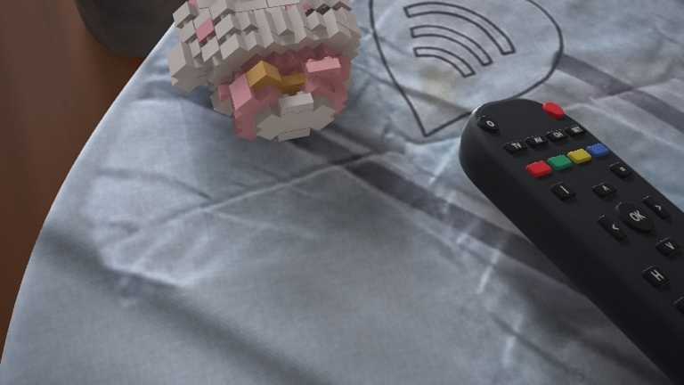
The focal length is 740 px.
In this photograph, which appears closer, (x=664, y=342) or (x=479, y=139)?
(x=664, y=342)

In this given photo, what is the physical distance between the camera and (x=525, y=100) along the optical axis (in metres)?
0.214

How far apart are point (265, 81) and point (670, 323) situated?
11.3 centimetres

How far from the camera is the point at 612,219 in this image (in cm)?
18.2

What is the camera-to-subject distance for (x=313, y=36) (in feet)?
0.672

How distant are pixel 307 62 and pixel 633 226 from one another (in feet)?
0.305

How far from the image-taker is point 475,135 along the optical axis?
19.2cm

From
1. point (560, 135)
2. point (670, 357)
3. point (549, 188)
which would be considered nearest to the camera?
point (670, 357)

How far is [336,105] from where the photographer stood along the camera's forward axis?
210 millimetres

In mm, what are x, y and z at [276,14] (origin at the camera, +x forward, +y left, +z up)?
(205, 18, 49)

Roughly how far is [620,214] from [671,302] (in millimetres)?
27

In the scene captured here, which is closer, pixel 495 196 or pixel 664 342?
pixel 664 342

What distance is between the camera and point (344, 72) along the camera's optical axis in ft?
0.687

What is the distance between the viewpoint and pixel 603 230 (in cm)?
17.7

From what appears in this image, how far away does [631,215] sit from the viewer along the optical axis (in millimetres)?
185

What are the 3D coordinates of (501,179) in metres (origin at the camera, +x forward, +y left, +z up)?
(0.186, -0.040, 0.003)
